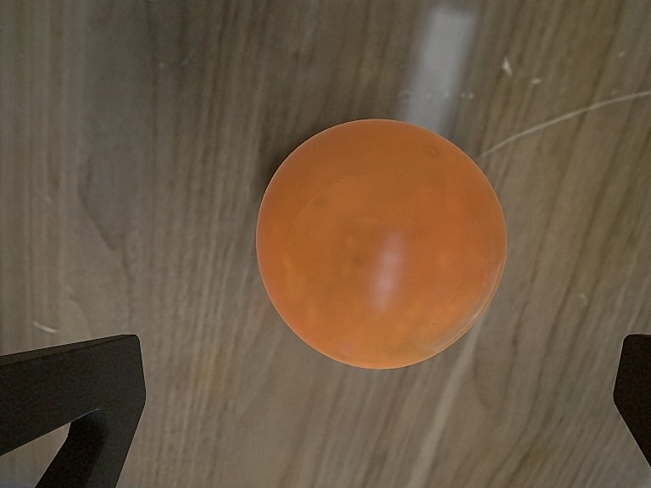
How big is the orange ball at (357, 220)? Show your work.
True size ≈ 6.9 cm
Edge pixels: (290, 153), (467, 330)
Apparent size = √((467 - 290)² + (330 - 153)²) = 250 px
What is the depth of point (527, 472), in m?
0.218
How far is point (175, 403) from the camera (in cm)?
20.9
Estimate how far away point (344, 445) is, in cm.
21.5
